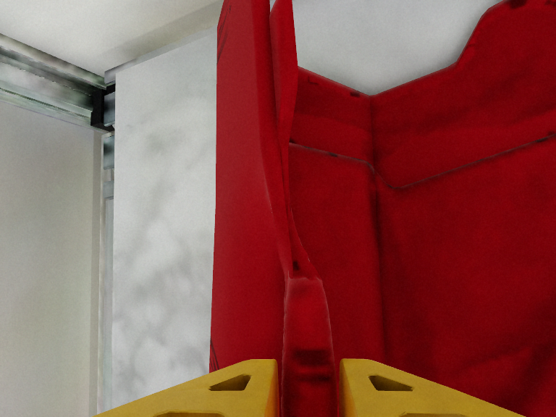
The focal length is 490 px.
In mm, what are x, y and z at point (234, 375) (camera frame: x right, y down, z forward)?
(-7, 26, 77)

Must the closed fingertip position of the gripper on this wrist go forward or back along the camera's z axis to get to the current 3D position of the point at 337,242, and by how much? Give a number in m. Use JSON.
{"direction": "forward", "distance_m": 0.085}

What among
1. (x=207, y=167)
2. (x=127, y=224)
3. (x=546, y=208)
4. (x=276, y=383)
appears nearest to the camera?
(x=276, y=383)

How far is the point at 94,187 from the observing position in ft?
1.187

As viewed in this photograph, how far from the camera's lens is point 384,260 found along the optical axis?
0.181 m

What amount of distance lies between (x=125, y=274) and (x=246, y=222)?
166 millimetres

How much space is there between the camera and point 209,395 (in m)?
0.070

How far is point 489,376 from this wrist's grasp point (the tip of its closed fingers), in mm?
94

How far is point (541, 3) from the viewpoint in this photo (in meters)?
0.170

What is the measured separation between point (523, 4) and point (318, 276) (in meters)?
0.138

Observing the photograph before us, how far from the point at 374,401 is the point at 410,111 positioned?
144mm

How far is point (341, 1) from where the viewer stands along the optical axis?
0.721 feet

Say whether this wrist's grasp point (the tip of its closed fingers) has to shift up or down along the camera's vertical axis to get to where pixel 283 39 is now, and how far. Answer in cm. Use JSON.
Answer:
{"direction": "up", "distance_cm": 7.1}

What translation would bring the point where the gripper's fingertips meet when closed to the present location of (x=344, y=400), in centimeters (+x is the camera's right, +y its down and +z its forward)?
(0.5, 0.0, -1.5)

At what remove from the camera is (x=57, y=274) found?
32.7cm

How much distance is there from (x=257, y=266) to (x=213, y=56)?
0.547 ft

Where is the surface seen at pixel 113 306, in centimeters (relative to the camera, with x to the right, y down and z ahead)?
(-9.2, 5.5, 27.4)

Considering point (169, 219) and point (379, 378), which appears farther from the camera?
point (169, 219)

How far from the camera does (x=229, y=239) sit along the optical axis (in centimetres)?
14.0

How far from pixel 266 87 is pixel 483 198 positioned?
0.301ft

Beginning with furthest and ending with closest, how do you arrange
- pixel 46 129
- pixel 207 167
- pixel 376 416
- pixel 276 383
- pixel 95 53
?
pixel 46 129
pixel 95 53
pixel 207 167
pixel 276 383
pixel 376 416

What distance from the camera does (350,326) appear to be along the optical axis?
0.562ft

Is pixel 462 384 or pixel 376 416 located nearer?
pixel 376 416

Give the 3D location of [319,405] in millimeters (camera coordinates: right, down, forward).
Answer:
(7, 32, 80)

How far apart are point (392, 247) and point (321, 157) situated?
4.3cm

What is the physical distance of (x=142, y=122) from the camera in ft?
0.920

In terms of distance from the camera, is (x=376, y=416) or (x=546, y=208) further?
(x=546, y=208)
